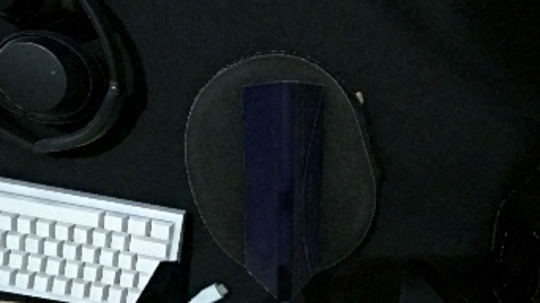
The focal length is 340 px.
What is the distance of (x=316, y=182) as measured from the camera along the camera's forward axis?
0.903ft

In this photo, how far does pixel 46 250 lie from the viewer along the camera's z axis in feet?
1.077

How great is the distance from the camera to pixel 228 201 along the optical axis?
0.958 feet

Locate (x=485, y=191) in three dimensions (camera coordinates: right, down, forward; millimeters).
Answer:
(224, 45, 358)

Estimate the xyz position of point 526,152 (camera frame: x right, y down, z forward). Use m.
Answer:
(0.259, 0.004, 0.353)

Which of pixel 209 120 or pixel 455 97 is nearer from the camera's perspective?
pixel 209 120

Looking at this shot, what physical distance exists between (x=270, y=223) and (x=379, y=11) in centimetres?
22.2

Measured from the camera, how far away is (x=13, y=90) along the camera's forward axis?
0.287 m

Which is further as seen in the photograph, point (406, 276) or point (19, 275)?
point (19, 275)

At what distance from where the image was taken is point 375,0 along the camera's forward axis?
1.088ft

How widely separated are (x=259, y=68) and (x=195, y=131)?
0.074 meters

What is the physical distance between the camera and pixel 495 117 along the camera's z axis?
0.348 m

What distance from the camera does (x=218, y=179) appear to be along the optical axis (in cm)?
28.9

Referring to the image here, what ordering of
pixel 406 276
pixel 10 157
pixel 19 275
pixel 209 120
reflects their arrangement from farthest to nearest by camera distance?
pixel 10 157 → pixel 19 275 → pixel 209 120 → pixel 406 276

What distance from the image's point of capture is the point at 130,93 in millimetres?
340

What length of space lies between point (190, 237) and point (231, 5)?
0.237 m

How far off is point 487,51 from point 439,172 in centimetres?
12.0
